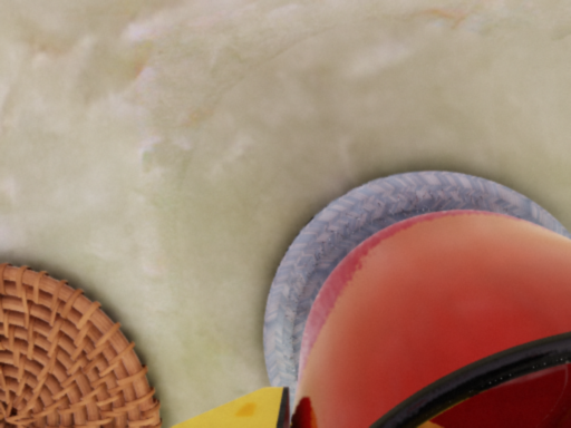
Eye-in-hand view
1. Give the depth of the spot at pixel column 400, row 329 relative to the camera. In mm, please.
About 67 mm
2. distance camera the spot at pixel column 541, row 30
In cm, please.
About 13.6 cm
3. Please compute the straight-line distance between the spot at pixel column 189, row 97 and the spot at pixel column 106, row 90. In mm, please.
About 26 mm
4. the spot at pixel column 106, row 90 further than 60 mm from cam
Yes
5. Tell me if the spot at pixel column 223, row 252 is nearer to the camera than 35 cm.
Yes
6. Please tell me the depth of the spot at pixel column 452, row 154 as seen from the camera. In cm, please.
About 14.3 cm
